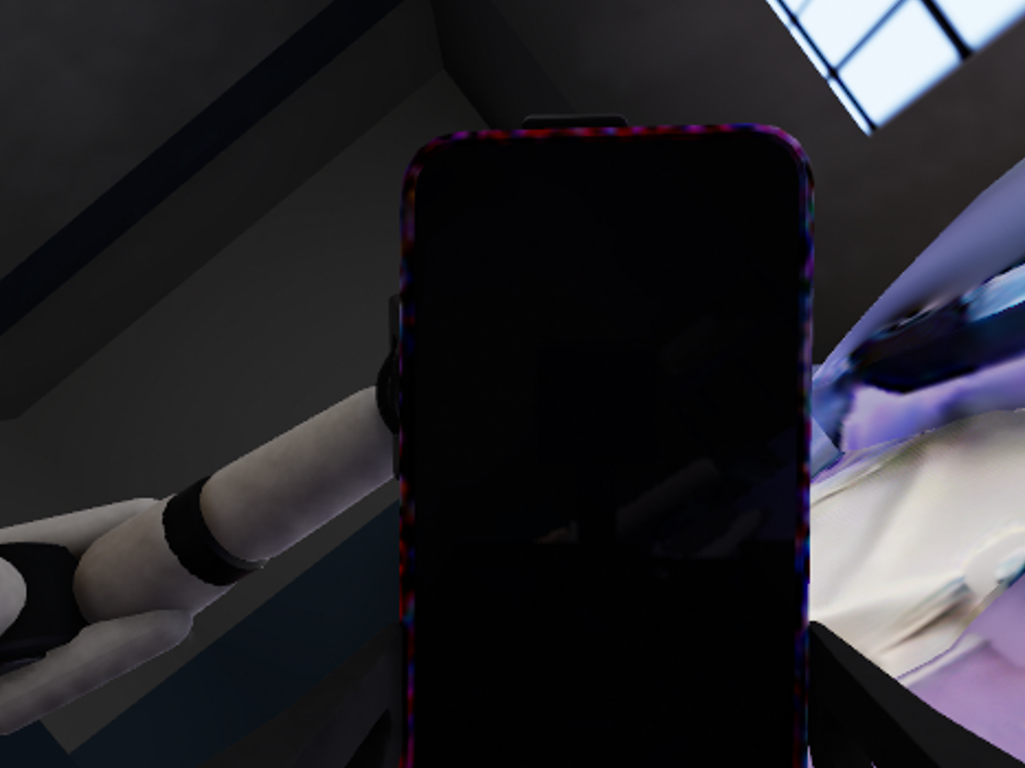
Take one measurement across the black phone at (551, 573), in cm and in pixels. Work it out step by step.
Physical size ≈ 7.2 cm
Edge pixels: (400, 573), (809, 573)
Apparent size = 809 - 400 = 409 px
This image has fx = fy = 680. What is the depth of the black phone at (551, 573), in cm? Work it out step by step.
Depth = focal length * physical size / apparent size = 680 * 7.2 / 409 = 12.0 cm
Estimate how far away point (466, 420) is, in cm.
11.9
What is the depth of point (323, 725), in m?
0.09
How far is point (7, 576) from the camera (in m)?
0.36
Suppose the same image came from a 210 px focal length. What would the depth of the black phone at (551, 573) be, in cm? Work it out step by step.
Depth = focal length * physical size / apparent size = 210 * 7.2 / 409 = 3.7 cm
